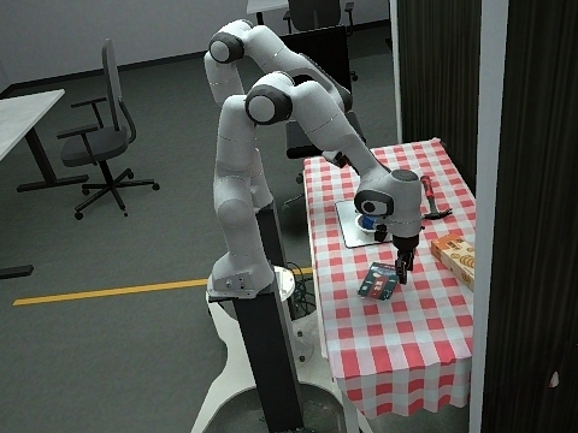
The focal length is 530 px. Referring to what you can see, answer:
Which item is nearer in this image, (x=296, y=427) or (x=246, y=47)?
(x=246, y=47)

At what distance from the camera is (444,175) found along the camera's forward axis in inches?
83.46

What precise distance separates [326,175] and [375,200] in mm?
863

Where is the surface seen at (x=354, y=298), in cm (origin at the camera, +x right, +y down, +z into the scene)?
(19.8, 25.0, 160.7)

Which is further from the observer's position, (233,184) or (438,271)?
(438,271)

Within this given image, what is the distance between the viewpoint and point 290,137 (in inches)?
126.49

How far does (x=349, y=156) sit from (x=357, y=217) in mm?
410

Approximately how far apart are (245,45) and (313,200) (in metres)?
0.673

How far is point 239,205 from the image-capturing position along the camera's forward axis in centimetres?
146.1

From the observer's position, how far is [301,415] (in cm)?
205.0

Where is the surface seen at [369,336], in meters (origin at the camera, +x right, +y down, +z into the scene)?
(0.222, 0.333, 1.476)

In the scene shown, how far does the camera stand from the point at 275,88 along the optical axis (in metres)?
1.319

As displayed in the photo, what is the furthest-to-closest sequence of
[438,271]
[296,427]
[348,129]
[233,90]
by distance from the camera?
[296,427], [233,90], [438,271], [348,129]

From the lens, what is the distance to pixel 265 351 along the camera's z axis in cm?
184.3

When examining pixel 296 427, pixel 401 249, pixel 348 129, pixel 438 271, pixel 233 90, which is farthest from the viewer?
pixel 296 427

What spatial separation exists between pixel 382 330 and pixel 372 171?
17.65 inches

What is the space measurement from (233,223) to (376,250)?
549 mm

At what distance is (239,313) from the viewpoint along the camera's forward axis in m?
1.741

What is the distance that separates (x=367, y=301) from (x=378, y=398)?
10.99 inches

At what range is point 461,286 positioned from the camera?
5.194 ft

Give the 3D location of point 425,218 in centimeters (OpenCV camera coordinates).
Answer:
(48.1, 0.6, 187.9)

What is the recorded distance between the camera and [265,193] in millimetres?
2114

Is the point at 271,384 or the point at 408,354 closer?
the point at 408,354
